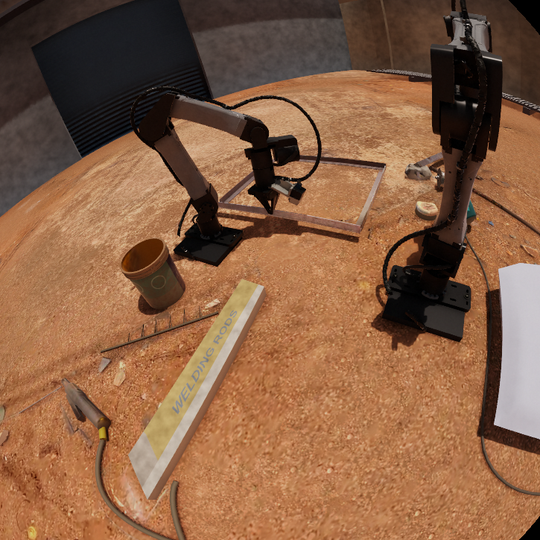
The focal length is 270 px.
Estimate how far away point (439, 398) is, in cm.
33.6
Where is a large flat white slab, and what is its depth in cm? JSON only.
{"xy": [531, 293], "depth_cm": 30.0}
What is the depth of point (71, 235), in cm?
124.3
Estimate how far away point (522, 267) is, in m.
0.35
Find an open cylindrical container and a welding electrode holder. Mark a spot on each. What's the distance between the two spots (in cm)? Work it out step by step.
Open cylindrical container: pixel (157, 270), depth ≈ 59.2 cm
Welding electrode holder: pixel (92, 415), depth ≈ 45.1 cm
Gap across the image ≈ 33.3 cm
Depth gap = 59.2 - 45.1 = 14.1 cm
Total distance = √(gap across the image² + depth gap²) = √(33.3² + 14.1²) = 36.2 cm
